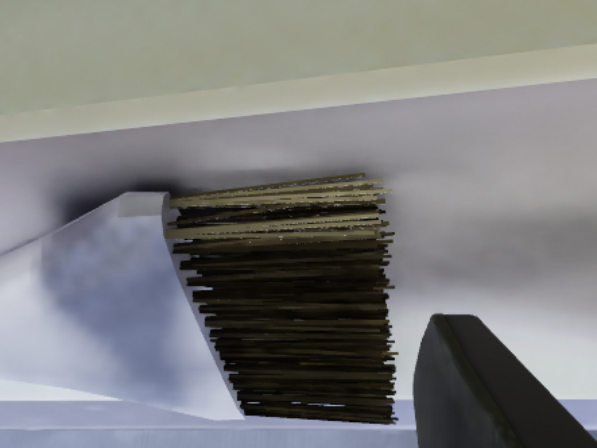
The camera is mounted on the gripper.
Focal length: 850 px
Which is nearer to the camera, would you say: the spot at pixel (x=469, y=362) or the brush at (x=104, y=306)?
(A) the spot at pixel (x=469, y=362)
(B) the brush at (x=104, y=306)

A

At what distance from the camera does the spot at pixel (x=132, y=168) appear?
(A) 12cm
(B) 6cm
(C) 22cm

A

Give the depth of the spot at pixel (x=274, y=196) relative to the camera.
(A) 11cm
(B) 44cm
(C) 6cm
(D) 22cm

A

Find the distance between the spot at pixel (x=78, y=82) and the camera.
(A) 3cm
(B) 6cm

B

